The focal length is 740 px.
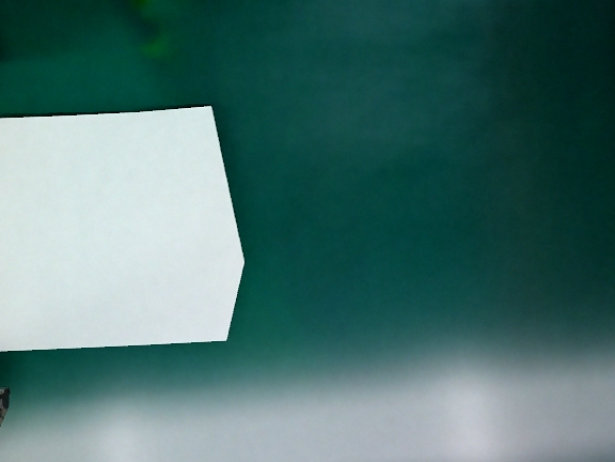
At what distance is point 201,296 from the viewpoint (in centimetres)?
18.9

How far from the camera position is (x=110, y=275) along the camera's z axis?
18.8 cm

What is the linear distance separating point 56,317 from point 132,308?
2.0 cm

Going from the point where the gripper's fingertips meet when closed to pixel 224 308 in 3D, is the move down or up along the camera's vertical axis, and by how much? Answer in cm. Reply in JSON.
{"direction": "down", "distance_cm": 1.9}

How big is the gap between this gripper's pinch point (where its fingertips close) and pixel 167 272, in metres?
0.051

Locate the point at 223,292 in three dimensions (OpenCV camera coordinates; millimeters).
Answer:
(-22, 16, 189)

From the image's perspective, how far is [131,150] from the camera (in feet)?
0.615

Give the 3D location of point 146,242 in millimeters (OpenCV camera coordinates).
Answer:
(-41, 3, 188)

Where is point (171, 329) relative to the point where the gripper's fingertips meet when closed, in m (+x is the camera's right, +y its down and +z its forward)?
(0.051, 0.025, 0.001)

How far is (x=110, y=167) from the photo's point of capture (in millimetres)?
187

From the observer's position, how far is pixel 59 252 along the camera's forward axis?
18.7 centimetres

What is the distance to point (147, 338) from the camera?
0.188m

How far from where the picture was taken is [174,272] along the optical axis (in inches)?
7.42

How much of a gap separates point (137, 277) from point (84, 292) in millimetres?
14

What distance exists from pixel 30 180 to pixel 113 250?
0.092ft

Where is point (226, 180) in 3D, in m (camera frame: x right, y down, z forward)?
(-0.021, -0.013, 0.190)

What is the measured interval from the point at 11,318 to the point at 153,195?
0.049 meters

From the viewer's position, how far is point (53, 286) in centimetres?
18.7

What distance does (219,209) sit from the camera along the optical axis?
0.618ft

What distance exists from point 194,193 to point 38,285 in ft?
0.153

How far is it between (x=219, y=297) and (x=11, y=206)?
5.9cm
